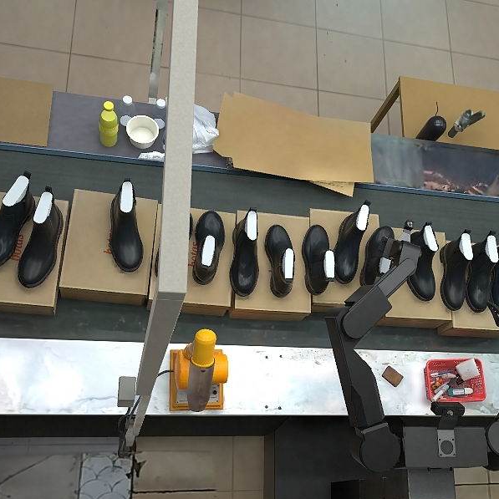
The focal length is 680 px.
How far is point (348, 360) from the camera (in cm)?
189.7
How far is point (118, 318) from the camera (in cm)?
220.8
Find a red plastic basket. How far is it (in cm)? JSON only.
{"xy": [482, 397], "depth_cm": 243.3}
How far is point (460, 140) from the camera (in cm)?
308.7
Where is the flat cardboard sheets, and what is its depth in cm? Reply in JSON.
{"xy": [260, 145], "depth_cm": 246.9}
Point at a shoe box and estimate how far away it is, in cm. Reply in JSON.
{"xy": [106, 278], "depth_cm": 210.9}
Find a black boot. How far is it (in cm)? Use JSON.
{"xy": [12, 208], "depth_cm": 194.5}
